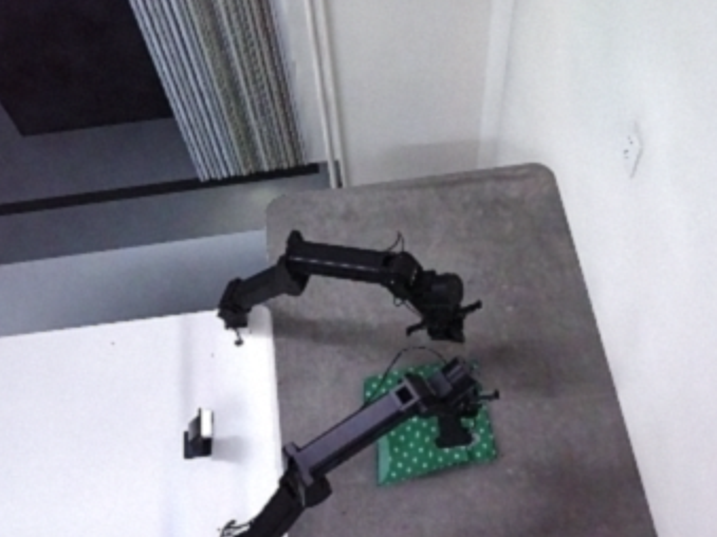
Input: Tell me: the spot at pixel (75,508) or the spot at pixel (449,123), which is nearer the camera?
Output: the spot at pixel (75,508)
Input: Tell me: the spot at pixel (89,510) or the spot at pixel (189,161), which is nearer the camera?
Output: the spot at pixel (89,510)
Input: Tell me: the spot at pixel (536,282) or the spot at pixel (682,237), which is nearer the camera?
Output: the spot at pixel (682,237)
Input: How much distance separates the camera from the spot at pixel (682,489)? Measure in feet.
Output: 5.0 feet
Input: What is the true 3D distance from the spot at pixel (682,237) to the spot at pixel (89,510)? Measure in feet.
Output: 4.4 feet
